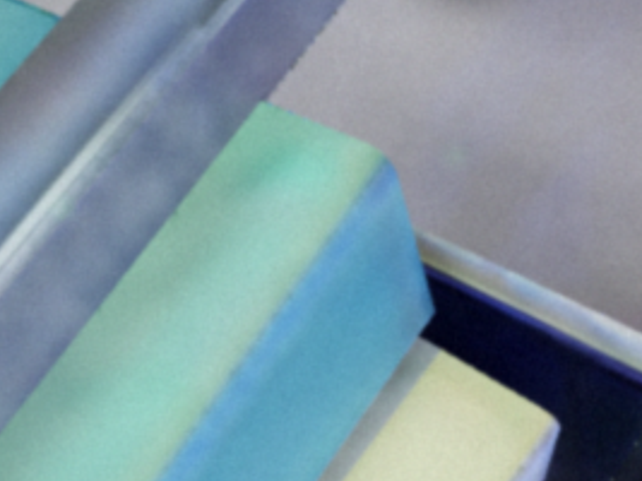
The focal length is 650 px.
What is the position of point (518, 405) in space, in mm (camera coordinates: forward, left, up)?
(61, -17, -15)

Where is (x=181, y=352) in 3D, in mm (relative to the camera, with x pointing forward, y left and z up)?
(41, 9, -7)

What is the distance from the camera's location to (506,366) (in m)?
0.087

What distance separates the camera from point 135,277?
44 millimetres

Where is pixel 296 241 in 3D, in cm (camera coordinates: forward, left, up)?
(4.4, 0.2, 0.0)

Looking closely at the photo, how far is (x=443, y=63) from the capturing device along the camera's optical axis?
17.9 cm

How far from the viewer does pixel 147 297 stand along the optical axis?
0.143 ft

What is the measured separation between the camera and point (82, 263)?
1.69 inches

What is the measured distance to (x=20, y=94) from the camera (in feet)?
0.155

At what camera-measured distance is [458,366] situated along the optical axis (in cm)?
6.3

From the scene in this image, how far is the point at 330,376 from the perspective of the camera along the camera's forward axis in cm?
5.1

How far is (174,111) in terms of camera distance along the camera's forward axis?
0.152ft
